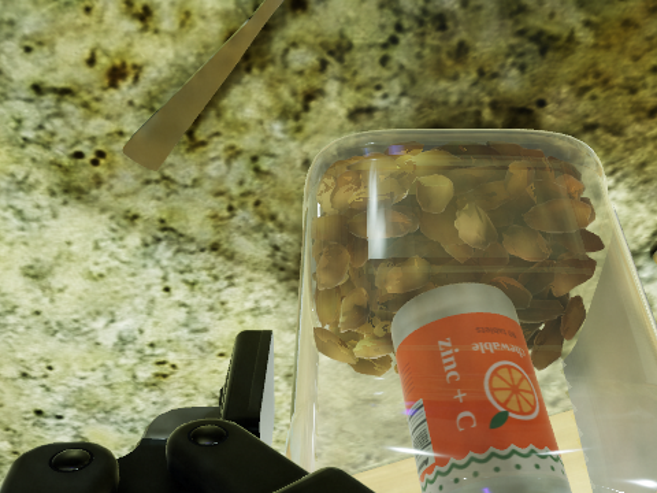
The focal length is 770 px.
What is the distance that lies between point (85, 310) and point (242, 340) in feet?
0.804

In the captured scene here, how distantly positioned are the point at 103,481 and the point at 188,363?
30.1 centimetres

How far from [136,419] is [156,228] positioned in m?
0.154

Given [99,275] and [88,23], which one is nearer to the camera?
[88,23]

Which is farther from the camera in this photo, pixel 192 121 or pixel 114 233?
pixel 114 233

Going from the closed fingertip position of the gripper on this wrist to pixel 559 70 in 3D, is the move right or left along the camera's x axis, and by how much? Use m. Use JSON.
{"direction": "right", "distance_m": 0.050}

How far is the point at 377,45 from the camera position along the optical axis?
268mm

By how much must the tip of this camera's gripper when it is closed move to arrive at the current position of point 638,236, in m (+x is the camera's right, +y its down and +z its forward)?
(0.101, -0.026, 0.156)

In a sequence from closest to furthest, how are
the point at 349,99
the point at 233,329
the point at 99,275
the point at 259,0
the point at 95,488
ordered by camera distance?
the point at 95,488 → the point at 259,0 → the point at 349,99 → the point at 99,275 → the point at 233,329

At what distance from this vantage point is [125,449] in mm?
461

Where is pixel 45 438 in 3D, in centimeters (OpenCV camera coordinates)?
(-16.6, 11.3, 45.4)

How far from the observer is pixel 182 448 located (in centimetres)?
10.9

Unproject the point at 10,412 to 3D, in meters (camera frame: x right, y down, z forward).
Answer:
(-0.179, 0.094, 0.435)

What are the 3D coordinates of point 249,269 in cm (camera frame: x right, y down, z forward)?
(-3.6, 1.0, 34.8)

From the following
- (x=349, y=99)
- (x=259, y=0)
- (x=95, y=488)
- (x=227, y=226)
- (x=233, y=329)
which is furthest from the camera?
(x=233, y=329)

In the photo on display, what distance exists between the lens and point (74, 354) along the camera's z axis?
0.396m

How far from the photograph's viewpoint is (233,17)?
10.30 inches

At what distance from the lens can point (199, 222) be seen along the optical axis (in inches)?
12.95

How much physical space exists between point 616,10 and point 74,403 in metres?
0.336

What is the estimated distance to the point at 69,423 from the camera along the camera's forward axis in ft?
1.450

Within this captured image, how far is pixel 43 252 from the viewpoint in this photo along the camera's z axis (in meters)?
0.344

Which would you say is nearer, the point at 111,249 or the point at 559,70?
the point at 559,70

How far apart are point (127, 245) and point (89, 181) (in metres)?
0.038

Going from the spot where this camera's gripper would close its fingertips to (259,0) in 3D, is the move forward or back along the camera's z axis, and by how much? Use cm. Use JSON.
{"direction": "forward", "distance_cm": 8.5}

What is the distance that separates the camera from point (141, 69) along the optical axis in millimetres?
277

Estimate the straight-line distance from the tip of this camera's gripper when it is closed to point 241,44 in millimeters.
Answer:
137

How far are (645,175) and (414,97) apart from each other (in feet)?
0.331
